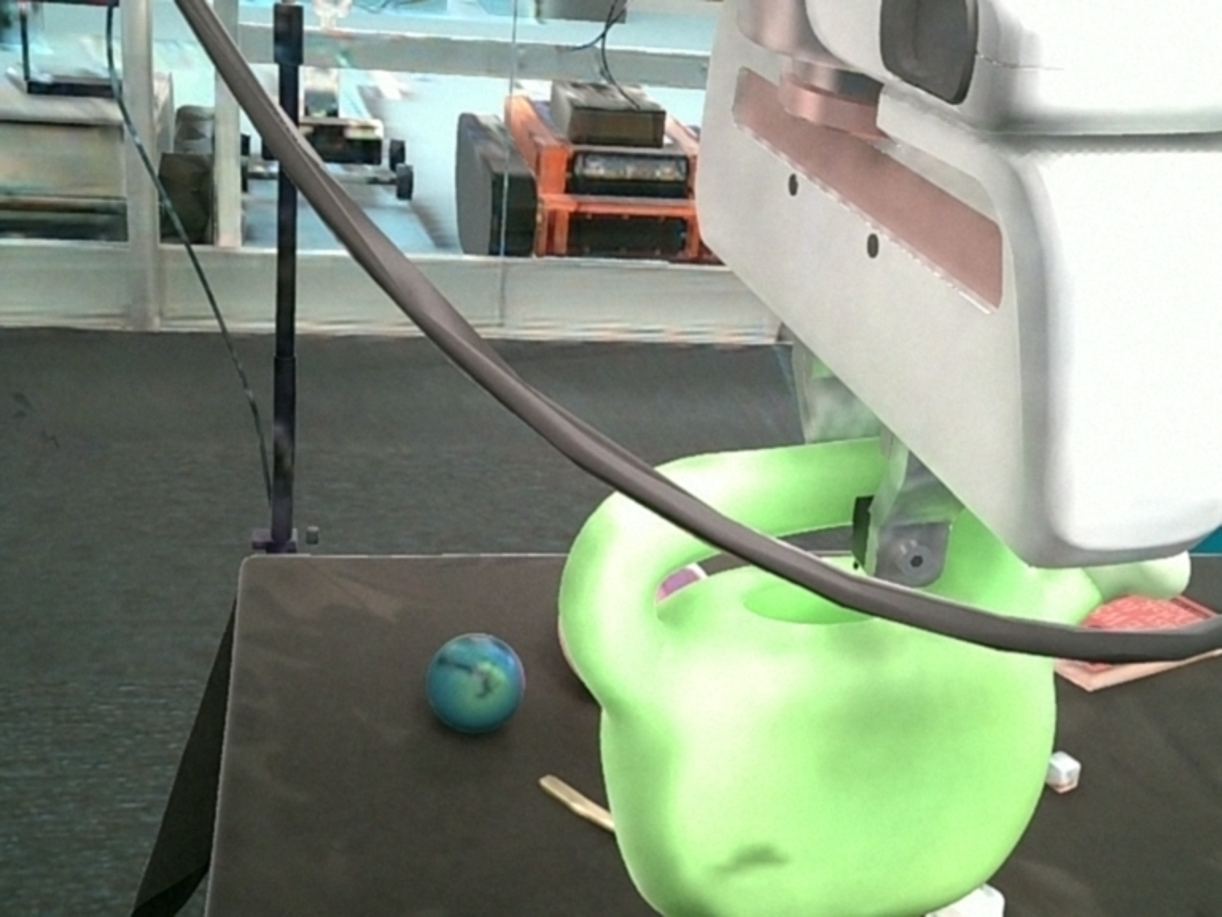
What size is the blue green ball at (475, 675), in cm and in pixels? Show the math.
Physical span: about 6.2 cm
Edge pixels: (475, 633), (475, 731)
Apparent span = 731 - 633 = 98 px
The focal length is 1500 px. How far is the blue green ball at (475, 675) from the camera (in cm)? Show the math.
Distance = focal length * physical span / apparent span = 1500 * 6.2 / 98 = 94.9 cm
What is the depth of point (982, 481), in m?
0.27
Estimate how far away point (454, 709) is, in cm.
93.9
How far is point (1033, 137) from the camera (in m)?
0.24
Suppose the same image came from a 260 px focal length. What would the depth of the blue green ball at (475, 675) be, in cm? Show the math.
Distance = focal length * physical span / apparent span = 260 * 6.2 / 98 = 16.4 cm
